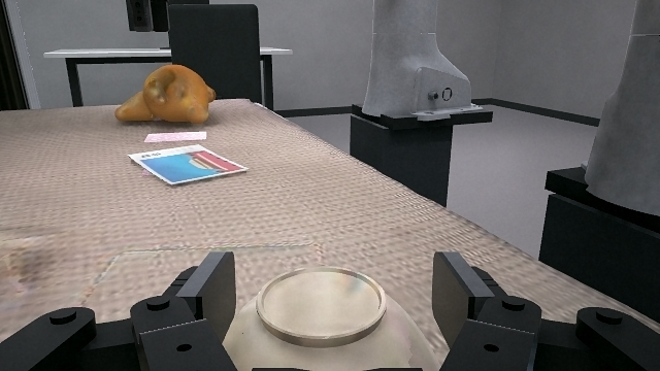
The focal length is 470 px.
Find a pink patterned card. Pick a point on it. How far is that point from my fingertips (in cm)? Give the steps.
Where the fingertips would meet: at (334, 281), depth: about 15.2 cm
Pink patterned card: at (155, 139), depth: about 69.4 cm
Forward = object depth - fingertip depth = 69.4 - 15.2 = 54.2 cm
Right of the fingertips: about -25.9 cm
Down from the fingertips: about -9.9 cm
Total distance = sqrt(forward^2 + right^2 + down^2) = sqrt(54.2^2 + (-25.9)^2 + (-9.9)^2) = 60.9 cm
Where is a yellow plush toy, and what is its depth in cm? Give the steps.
Location: (172, 98)
Edges: (164, 119), (166, 65)
Apparent span = sqrt((166 - 164)^2 + (119 - 65)^2) = 54 px
Real span: about 9.2 cm
Distance from the camera = focal length * real span / apparent span = 470 * 9.2 / 54 = 80.1 cm
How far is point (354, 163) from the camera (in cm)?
57.7
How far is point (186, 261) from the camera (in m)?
0.33
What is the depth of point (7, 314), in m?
0.27
